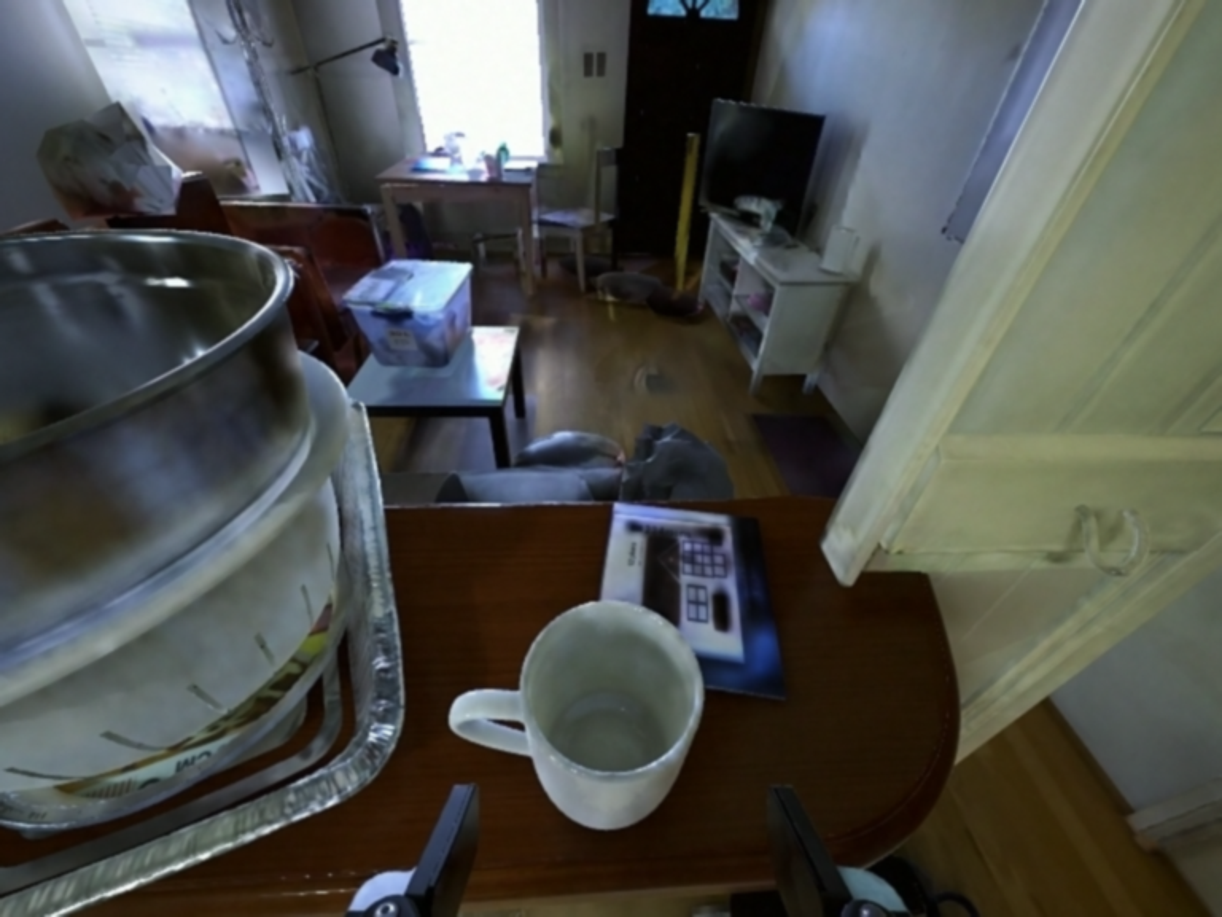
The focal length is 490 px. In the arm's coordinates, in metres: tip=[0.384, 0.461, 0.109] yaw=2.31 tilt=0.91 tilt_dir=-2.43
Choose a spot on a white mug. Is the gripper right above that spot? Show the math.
White mug: at (630, 671)
Spot straight below the gripper: (605, 881)
Gap right in the picture ≈ 0.012 m
Gap up in the picture ≈ 0.086 m
Picture right, in the arm's axes = (cos(yaw), sin(yaw)) = (cos(2.31), sin(2.31)) = (-0.674, 0.739)
Picture up, in the arm's axes = (-sin(yaw), cos(yaw)) = (-0.739, -0.674)
Move = gap right * picture right + gap up * picture up = 0.012 * (-0.674, 0.739) + 0.086 * (-0.739, -0.674) = (-0.072, -0.049) m
Goal = tip + move = (0.384, 0.461) + (-0.072, -0.049) = (0.312, 0.412) m
Distance to move = sqrt((-0.072)^2 + (-0.049)^2) = 0.087 m
Lined up (within 0.02 m)? 0.087 >= 0.02, so no
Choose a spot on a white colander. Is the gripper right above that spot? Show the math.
White colander: at (234, 612)
Spot straight below the gripper: (605, 881)
Gap right in the picture ≈ -0.170 m
Gap up in the picture ≈ 0.069 m
Picture right, in the arm's axes = (cos(yaw), sin(yaw)) = (cos(2.31), sin(2.31)) = (-0.674, 0.739)
Picture up, in the arm's axes = (-sin(yaw), cos(yaw)) = (-0.739, -0.674)
Move = gap right * picture right + gap up * picture up = -0.170 * (-0.674, 0.739) + 0.069 * (-0.739, -0.674) = (0.064, -0.172) m
Goal = tip + move = (0.384, 0.461) + (0.064, -0.172) = (0.448, 0.289) m
Distance to move = sqrt(0.064^2 + (-0.172)^2) = 0.184 m
Lined up (within 0.02 m)? 0.184 >= 0.02, so no
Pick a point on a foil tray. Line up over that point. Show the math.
Foil tray: at (77, 806)
Spot straight below the gripper: (605, 881)
Gap right in the picture ≈ -0.257 m
Gap up in the picture ≈ 0.019 m
Picture right, in the arm's axes = (cos(yaw), sin(yaw)) = (cos(2.31), sin(2.31)) = (-0.674, 0.739)
Picture up, in the arm's axes = (-sin(yaw), cos(yaw)) = (-0.739, -0.674)
Move = gap right * picture right + gap up * picture up = -0.257 * (-0.674, 0.739) + 0.019 * (-0.739, -0.674) = (0.159, -0.203) m
Goal = tip + move = (0.384, 0.461) + (0.159, -0.203) = (0.543, 0.258) m
Distance to move = sqrt(0.159^2 + (-0.203)^2) = 0.258 m
Lined up before the move (within 0.02 m)? 0.258 >= 0.02, so no
